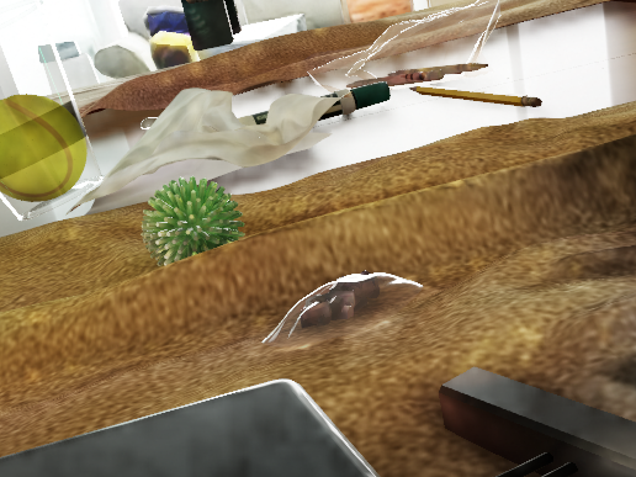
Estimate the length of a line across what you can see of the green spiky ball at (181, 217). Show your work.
Physical span: about 3.7 cm
Endpoints: (143, 231), (231, 200)
Span in the image = sqrt((231 - 143)^2 + (231 - 200)^2) = 93 px
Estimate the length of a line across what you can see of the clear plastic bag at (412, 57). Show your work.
Physical span: about 14.3 cm
Endpoints: (319, 85), (489, 35)
Span in the image = sqrt((489 - 319)^2 + (85 - 35)^2) = 177 px
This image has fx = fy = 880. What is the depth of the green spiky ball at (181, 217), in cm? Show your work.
Distance = focal length * physical span / span in the image = 880 * 3.7 / 93 = 35.0 cm
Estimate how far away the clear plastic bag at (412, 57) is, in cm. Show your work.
Distance = focal length * physical span / span in the image = 880 * 14.3 / 177 = 71.1 cm
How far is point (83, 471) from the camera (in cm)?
15.4
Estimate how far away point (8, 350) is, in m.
0.29
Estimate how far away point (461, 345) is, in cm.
21.0
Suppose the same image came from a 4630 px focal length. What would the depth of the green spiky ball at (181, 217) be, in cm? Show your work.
Distance = focal length * physical span / span in the image = 4630 * 3.7 / 93 = 184.2 cm
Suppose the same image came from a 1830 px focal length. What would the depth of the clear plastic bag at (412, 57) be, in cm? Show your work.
Distance = focal length * physical span / span in the image = 1830 * 14.3 / 177 = 147.8 cm
